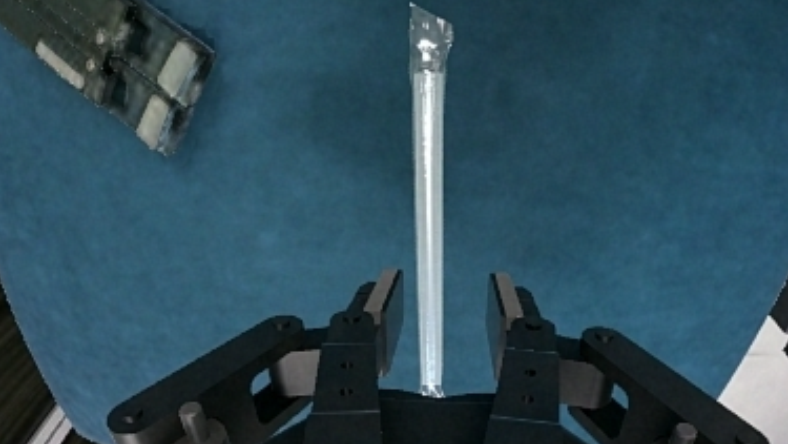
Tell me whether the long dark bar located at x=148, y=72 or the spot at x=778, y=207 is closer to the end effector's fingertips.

The long dark bar located at x=148, y=72.

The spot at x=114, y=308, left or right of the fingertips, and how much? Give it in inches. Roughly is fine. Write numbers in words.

Nine inches left.

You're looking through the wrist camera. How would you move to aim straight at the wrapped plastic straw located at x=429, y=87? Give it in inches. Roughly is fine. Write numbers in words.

Zero inches left / three inches up.

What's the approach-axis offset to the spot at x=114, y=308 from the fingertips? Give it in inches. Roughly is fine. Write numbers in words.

Three inches.

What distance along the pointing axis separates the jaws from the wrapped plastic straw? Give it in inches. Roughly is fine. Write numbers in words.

Two inches.

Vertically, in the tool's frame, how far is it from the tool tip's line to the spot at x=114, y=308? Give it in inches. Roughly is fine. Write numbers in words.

Two inches down.

